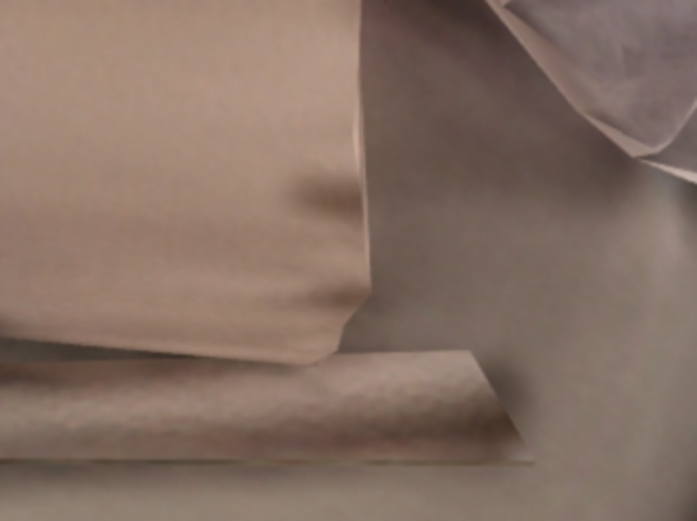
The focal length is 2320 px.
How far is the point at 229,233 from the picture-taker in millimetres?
346

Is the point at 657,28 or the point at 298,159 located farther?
the point at 657,28

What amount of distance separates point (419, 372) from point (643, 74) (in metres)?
0.071

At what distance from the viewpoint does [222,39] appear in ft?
1.078

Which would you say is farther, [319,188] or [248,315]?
[248,315]

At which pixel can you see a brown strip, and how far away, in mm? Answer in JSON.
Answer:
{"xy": [446, 406], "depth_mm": 420}

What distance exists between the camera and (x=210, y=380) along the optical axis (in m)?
0.415

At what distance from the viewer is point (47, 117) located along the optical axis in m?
0.332

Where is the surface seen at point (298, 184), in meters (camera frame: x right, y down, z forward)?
(-0.007, -0.011, 0.341)

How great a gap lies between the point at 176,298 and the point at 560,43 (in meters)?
0.078

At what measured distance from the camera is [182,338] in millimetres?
383

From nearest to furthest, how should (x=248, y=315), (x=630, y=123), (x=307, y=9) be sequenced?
1. (x=307, y=9)
2. (x=248, y=315)
3. (x=630, y=123)

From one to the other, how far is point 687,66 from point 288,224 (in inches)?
3.34

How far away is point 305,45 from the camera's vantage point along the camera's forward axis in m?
0.330

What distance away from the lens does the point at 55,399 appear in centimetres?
40.8

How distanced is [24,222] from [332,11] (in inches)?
2.24

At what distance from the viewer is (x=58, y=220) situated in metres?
0.343

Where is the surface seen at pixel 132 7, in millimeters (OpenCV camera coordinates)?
(-30, -36, 325)
